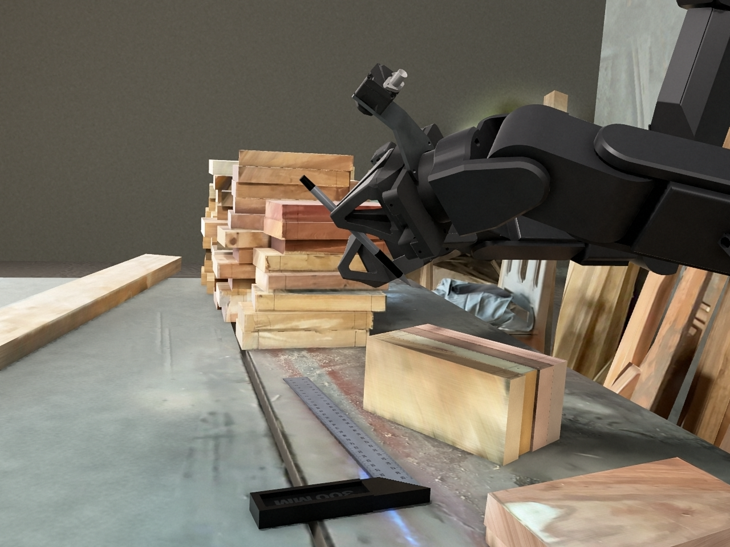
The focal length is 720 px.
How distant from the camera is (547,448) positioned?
0.69 m

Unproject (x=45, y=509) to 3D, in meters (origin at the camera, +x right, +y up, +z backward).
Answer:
(-0.234, -0.173, -0.528)

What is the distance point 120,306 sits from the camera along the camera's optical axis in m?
1.18

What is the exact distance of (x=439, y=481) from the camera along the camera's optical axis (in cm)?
60.5

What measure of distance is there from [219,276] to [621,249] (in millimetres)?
684

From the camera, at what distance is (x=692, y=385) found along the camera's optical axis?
2.23m

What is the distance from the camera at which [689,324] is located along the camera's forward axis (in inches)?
82.71

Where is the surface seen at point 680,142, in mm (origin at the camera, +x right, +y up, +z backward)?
(216, 90, -494)

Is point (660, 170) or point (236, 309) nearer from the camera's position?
point (660, 170)

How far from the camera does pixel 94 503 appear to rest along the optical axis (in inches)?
21.25

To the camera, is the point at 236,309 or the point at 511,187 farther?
the point at 236,309

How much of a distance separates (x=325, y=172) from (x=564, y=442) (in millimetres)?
584

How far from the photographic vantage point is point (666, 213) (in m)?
0.49

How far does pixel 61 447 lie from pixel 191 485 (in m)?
0.14

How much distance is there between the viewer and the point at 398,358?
0.72 metres

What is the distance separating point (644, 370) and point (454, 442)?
169.3 centimetres

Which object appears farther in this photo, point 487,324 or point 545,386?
point 487,324
